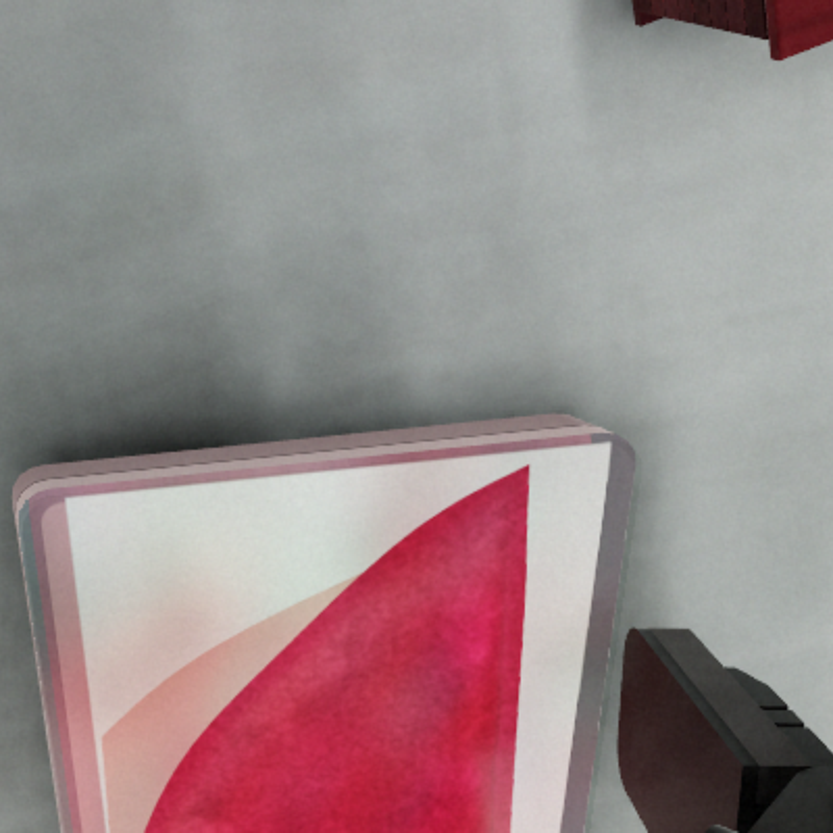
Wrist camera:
alignment offset from the tool axis to the point at [523, 271] = right 3.0 centimetres / up 5.4 centimetres
the point at [440, 230] left/right from fingers = right 1.9 centimetres
the point at [523, 271] camera distance = 14.8 centimetres
